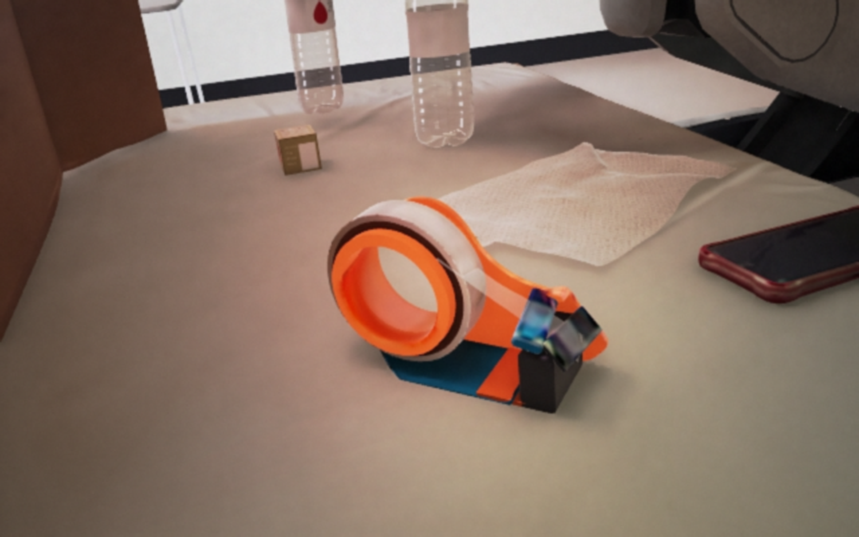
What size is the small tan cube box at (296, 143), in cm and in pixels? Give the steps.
True span ≈ 5.2 cm
Edge pixels: (294, 127), (301, 171)
Span in pixels = √((301 − 294)² + (171 − 127)²) = 45 px
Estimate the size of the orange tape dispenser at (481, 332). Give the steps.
True span ≈ 15.6 cm
Edge pixels: (337, 232), (567, 391)
Span in pixels = √((567 − 337)² + (391 − 232)²) = 280 px
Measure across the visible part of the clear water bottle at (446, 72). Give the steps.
True span ≈ 6.8 cm
Edge pixels: (410, 74), (470, 71)
Span in pixels = √((470 − 410)² + (74 − 71)²) = 60 px
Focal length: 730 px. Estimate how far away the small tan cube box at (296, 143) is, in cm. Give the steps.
Depth = focal length × true span / span in pixels = 730 × 5.2 / 45 = 84.4 cm
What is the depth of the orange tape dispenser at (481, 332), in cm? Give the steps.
Depth = focal length × true span / span in pixels = 730 × 15.6 / 280 = 40.7 cm
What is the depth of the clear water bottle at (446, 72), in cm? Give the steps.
Depth = focal length × true span / span in pixels = 730 × 6.8 / 60 = 82.7 cm
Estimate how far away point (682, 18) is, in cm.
85.4
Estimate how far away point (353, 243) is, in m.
0.409
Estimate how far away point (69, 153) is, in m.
0.893
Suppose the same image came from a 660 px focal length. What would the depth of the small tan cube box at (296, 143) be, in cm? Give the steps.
Depth = focal length × true span / span in pixels = 660 × 5.2 / 45 = 76.3 cm
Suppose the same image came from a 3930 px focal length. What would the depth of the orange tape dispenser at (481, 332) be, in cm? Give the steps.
Depth = focal length × true span / span in pixels = 3930 × 15.6 / 280 = 219.0 cm
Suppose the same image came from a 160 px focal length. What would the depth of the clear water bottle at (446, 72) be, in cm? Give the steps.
Depth = focal length × true span / span in pixels = 160 × 6.8 / 60 = 18.1 cm
